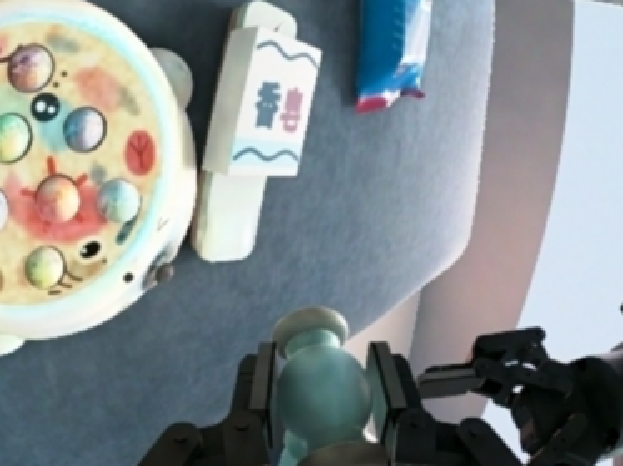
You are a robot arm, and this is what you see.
Q: Which one's closer to the fingers, the white soap box at [244, 133] or the blue snack bag at [395, 9]?
A: The white soap box
